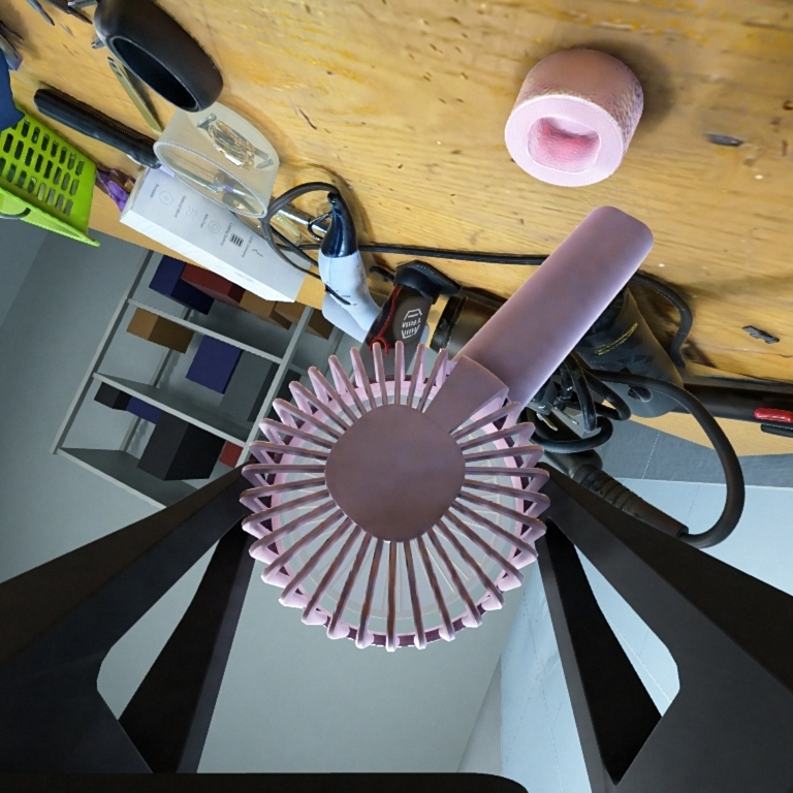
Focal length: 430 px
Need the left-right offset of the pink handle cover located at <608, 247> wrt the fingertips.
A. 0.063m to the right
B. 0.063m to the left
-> A
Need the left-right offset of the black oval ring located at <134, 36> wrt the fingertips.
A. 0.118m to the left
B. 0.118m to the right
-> A
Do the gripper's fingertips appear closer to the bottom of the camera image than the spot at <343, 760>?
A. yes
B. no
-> B
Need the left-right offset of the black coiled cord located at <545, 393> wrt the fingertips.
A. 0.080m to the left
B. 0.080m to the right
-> B
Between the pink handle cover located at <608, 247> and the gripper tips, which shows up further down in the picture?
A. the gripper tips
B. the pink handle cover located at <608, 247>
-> A
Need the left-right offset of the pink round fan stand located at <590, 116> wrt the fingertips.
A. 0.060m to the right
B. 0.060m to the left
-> A
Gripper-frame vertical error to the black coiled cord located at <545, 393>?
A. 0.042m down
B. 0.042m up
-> A
